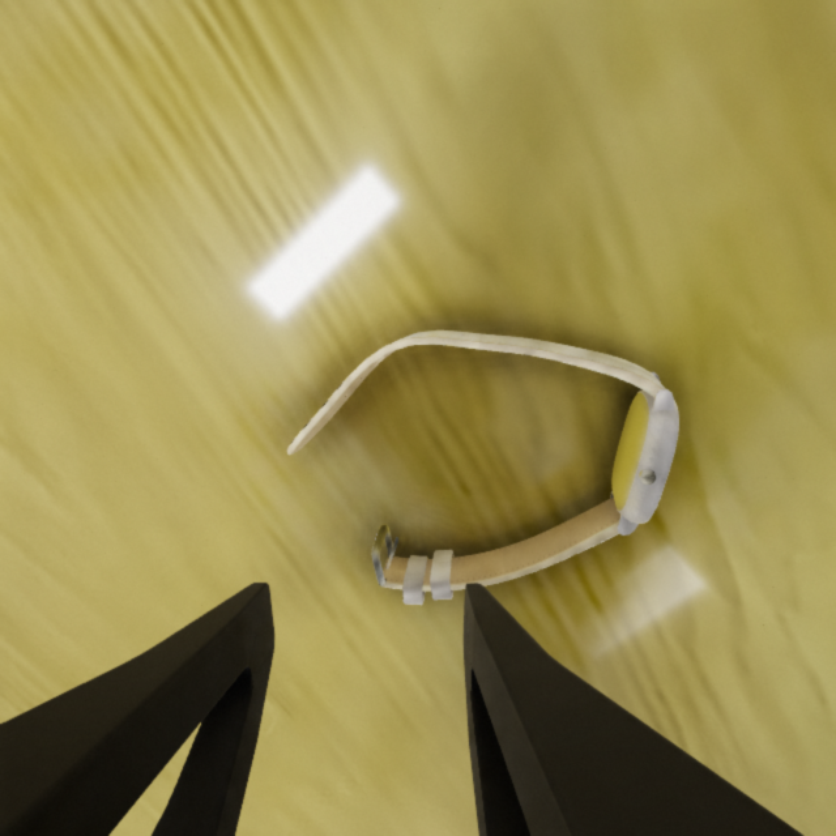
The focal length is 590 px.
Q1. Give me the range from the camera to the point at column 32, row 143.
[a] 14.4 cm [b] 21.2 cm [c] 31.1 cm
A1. a

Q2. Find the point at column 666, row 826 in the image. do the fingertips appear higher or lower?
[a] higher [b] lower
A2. a

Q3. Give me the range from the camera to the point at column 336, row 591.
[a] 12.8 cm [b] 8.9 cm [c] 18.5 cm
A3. c

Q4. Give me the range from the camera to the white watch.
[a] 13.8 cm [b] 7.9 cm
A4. a

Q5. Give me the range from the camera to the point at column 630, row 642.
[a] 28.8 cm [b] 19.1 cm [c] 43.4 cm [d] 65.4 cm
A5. b

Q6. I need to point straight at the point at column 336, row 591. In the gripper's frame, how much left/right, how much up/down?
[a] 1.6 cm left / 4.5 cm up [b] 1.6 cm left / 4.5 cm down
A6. b

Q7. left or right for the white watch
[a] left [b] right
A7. b

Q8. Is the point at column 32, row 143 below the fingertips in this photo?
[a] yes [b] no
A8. b

